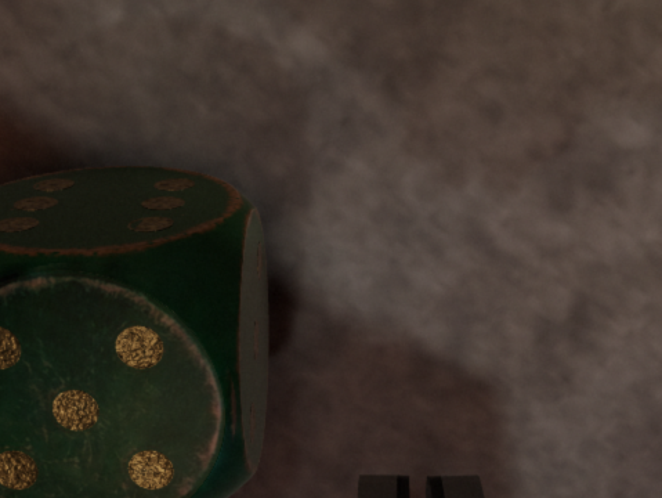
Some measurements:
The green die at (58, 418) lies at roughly 15.8cm from the camera.
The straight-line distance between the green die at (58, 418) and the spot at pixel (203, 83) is 6.6cm.
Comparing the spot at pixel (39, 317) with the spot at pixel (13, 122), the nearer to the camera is the spot at pixel (39, 317).
